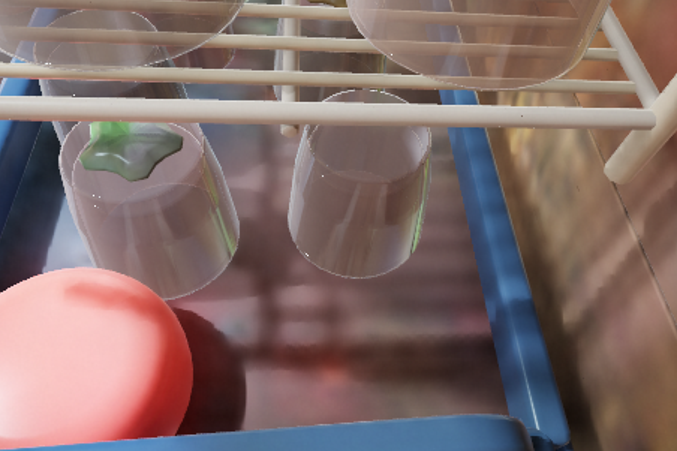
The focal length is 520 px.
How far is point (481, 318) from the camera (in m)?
0.232
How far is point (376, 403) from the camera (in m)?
0.206
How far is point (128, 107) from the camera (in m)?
0.119
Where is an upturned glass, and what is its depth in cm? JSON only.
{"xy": [339, 209], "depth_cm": 20.4}
